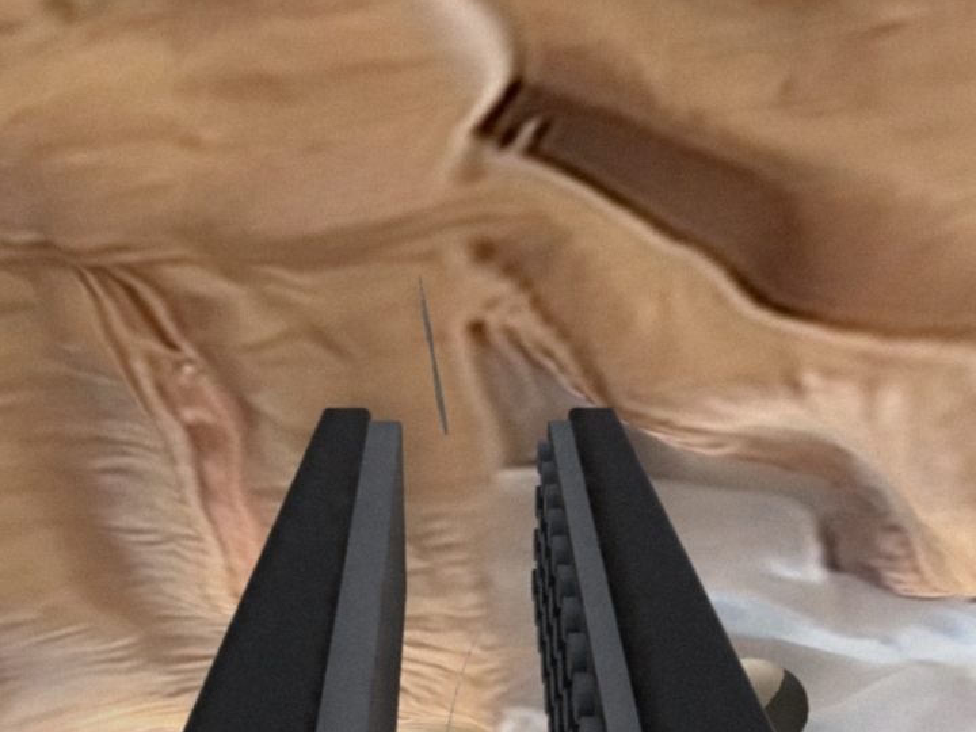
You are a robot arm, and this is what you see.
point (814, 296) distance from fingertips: 4.2 cm
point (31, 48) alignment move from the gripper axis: 4.1 cm to the left, then 4.1 cm up
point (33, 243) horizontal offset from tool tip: 4.3 cm to the left
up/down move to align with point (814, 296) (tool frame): 1.8 cm up
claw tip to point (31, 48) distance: 6.1 cm
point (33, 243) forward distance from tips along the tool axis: 1.5 cm
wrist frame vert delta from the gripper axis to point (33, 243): 2.3 cm up
